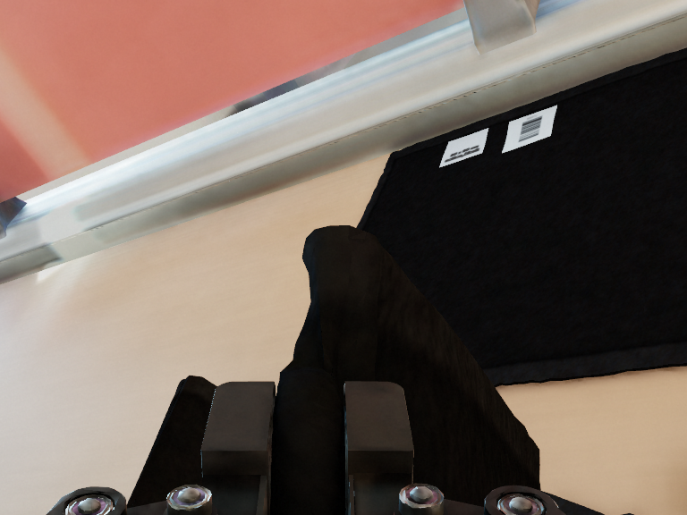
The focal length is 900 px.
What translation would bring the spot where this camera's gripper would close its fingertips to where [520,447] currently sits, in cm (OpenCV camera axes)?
(5.2, 2.6, 12.1)

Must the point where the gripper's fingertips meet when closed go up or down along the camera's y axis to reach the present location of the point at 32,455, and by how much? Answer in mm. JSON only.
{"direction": "down", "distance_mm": 131}

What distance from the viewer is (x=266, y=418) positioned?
110 millimetres

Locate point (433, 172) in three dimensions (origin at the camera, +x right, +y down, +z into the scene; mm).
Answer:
(71, -67, 708)

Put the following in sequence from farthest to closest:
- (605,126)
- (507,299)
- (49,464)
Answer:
(49,464) → (605,126) → (507,299)

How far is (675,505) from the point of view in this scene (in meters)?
0.37

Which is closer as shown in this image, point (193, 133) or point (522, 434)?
point (522, 434)

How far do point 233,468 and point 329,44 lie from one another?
0.72 metres

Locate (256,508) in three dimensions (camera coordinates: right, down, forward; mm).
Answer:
(-9, 27, 97)

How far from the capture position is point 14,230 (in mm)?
1050

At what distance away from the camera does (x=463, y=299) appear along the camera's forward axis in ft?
1.82

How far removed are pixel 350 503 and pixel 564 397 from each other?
1.223 feet

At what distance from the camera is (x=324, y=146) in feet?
2.68

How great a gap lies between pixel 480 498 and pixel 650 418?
26.9 centimetres

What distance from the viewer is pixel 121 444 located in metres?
0.64

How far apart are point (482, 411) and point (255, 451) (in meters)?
0.10

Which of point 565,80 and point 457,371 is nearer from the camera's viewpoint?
point 457,371

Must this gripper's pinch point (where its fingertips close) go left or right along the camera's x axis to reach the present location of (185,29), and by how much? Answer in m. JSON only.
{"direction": "left", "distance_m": 0.141}

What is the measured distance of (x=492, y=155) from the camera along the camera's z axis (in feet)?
2.23

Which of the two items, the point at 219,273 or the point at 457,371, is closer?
the point at 457,371

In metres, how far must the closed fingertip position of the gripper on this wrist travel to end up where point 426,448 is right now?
0.03

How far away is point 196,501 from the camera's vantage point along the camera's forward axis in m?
0.09

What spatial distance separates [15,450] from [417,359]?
0.65 meters

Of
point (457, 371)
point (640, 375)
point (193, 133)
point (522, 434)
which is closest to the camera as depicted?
point (457, 371)

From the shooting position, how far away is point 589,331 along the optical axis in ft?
1.56

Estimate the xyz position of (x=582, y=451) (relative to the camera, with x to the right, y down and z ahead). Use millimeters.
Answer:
(111, 90, 419)

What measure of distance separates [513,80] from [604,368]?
33.7 cm
